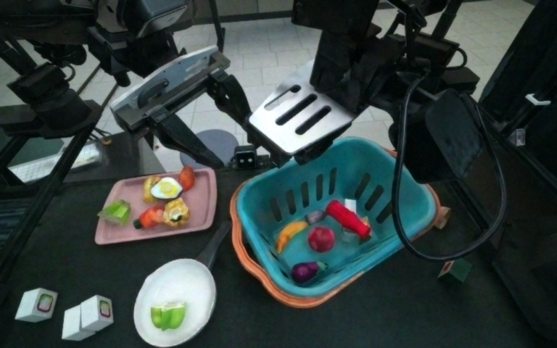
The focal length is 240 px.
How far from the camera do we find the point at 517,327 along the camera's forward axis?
0.335 meters

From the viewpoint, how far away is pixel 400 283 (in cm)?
37.7

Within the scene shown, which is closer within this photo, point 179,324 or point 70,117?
point 179,324

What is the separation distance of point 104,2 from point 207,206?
335 millimetres

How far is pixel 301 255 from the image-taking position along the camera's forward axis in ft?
1.341

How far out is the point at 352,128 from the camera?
1729 millimetres

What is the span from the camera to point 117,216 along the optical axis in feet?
1.427

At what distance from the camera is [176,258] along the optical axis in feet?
1.370

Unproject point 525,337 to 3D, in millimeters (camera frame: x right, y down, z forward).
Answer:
(339, 225, 327)

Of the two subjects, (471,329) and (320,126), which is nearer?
(320,126)

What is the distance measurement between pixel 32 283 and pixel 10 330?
0.218ft

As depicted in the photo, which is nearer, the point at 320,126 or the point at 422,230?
the point at 320,126

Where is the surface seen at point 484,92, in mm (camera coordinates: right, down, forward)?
(543, -215, 628)

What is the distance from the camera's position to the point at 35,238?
0.454 metres

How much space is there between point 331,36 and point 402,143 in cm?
8.1

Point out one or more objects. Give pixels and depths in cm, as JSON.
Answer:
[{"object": "ketchup", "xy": [357, 225], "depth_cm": 36.8}, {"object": "white frying pan", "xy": [196, 274], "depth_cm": 39.5}, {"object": "orange brown food", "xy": [283, 236], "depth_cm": 41.0}]

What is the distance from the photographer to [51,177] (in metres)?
0.528

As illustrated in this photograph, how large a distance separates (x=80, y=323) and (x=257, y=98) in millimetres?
1891
